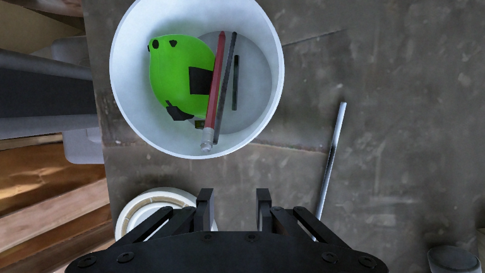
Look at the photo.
How far must the arm move sideways so the gripper is aligned with the thin metal rod located at (220,114)? Answer: 1.3 centimeters to the left
Does the TCP fall short of the spot at (353,72) after 5 centimeters along its heading? Answer: yes
what correction lines the end effector up with the green tape measure? horizontal and vertical Answer: 4.7 centimeters to the left and 7.6 centimeters up
What is the distance between the camera and the green tape measure? Answer: 16.7 centimeters
what's the forward distance to the thin metal rod located at (220,114) from the fingertips along the gripper's axis Answer: 5.2 centimeters
To aim straight at the thin metal rod located at (220,114), how far up or down in the tool frame should the gripper travel? Answer: 4.9 centimeters up
Compute the x-y correction (end-effector frame, no approach) needed to point the gripper at the red pencil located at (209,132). Answer: 1.7 centimeters to the left and 3.8 centimeters up
How far is the spot at (185,53) from the end of the gripper fingers? Answer: 11.0 centimeters
